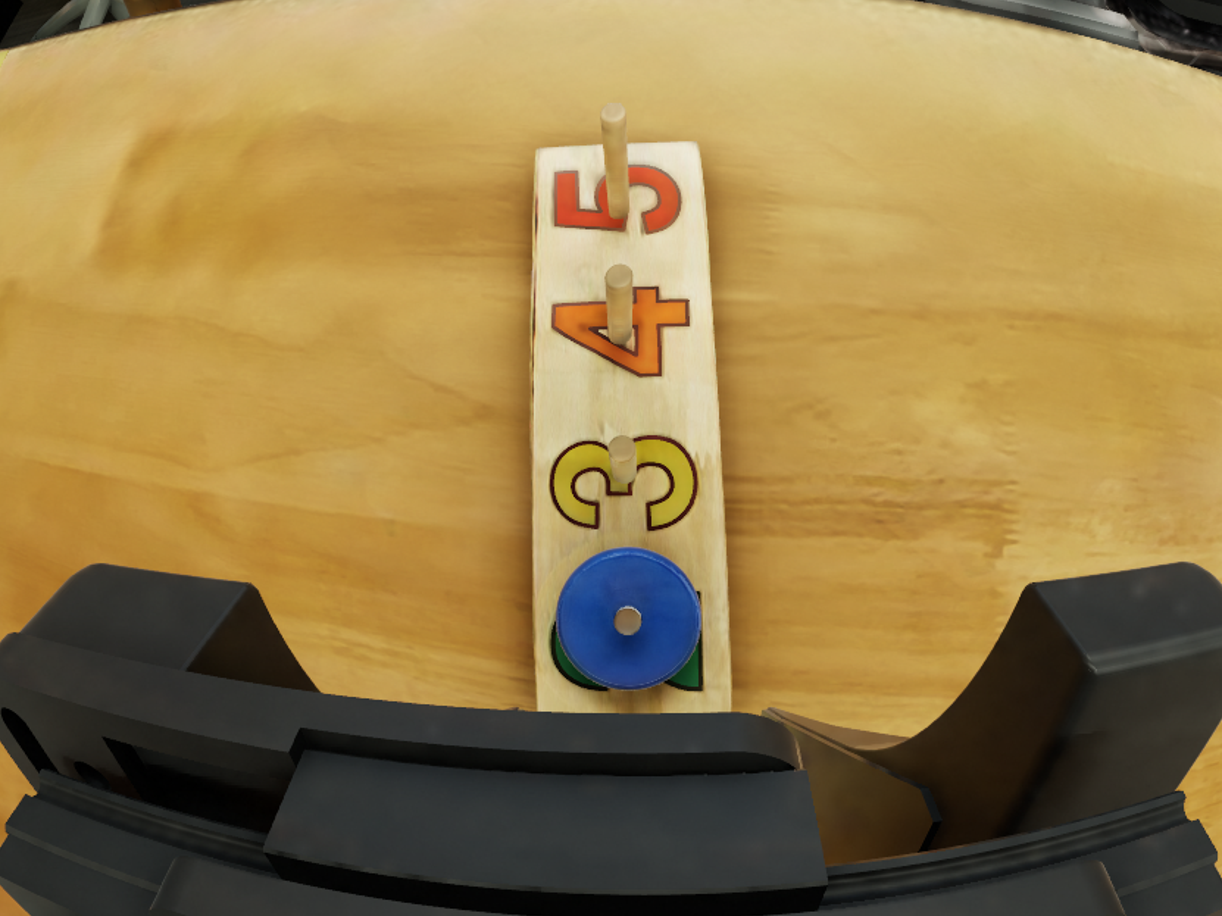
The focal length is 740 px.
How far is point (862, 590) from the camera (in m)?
0.205
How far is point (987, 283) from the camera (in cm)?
23.1
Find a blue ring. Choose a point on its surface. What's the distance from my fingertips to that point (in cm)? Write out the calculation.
Where the fingertips would meet: at (643, 725), depth ≈ 14.8 cm
Blue ring: at (609, 575), depth ≈ 18.7 cm
Ahead = object depth - fingertip depth = 18.7 - 14.8 = 3.9 cm
Right of the fingertips ≈ -0.8 cm
Down from the fingertips ≈ -2.4 cm
Total distance = sqrt(ahead^2 + right^2 + down^2) = sqrt(3.9^2 + (-0.8)^2 + (-2.4)^2) = 4.6 cm
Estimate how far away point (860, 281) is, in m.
0.232
